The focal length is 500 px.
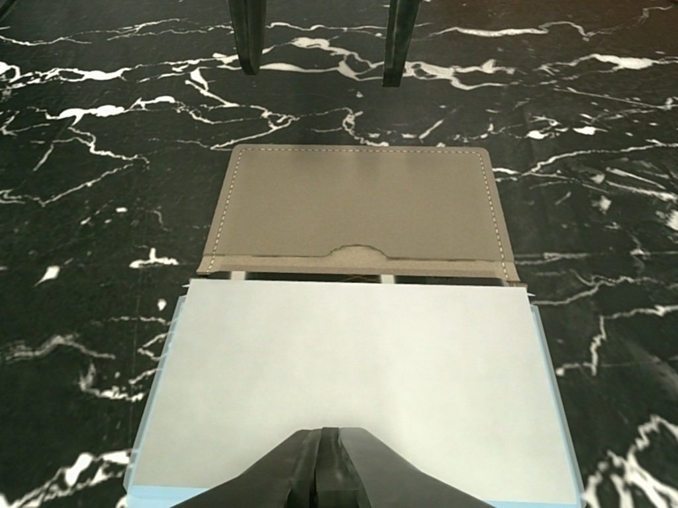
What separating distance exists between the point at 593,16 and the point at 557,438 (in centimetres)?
27.0

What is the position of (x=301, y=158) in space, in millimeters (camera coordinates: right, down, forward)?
(-15, -39, 203)

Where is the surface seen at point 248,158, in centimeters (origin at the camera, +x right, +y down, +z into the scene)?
(-3.7, -3.9, 20.4)

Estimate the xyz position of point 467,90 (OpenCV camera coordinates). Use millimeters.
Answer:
(61, -78, 240)

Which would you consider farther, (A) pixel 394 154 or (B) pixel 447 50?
(B) pixel 447 50

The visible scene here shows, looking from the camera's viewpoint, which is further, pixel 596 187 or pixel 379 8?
pixel 379 8

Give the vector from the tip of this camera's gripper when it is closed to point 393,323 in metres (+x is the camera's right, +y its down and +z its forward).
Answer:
(0.015, -0.009, 0.044)

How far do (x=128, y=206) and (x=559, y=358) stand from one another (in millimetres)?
160

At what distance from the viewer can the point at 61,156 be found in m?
0.213

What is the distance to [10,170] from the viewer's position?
20.7cm

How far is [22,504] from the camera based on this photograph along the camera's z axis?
0.123 m

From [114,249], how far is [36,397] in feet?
0.184

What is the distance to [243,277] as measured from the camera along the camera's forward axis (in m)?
0.143

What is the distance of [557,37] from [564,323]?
7.46 inches

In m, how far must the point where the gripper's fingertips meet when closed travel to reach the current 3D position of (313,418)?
0.030

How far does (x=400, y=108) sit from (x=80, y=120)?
14.7cm

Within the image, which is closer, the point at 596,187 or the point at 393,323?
the point at 393,323

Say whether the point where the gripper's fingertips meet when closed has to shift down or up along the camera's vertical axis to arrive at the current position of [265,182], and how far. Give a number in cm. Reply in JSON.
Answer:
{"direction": "up", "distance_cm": 5.5}

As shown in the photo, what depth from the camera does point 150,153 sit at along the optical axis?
0.698ft

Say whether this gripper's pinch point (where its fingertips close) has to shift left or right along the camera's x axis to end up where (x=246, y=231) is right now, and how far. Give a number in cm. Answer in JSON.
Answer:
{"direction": "left", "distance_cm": 3.2}

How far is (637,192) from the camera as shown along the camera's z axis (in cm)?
19.2

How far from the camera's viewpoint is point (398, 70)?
0.155 meters

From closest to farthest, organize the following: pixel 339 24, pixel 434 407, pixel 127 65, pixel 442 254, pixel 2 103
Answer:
1. pixel 434 407
2. pixel 442 254
3. pixel 2 103
4. pixel 127 65
5. pixel 339 24

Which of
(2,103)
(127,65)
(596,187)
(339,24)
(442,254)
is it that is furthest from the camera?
(339,24)

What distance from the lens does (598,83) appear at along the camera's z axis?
0.242 metres

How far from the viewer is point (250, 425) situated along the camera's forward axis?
11.4 centimetres

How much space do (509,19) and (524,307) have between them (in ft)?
0.720
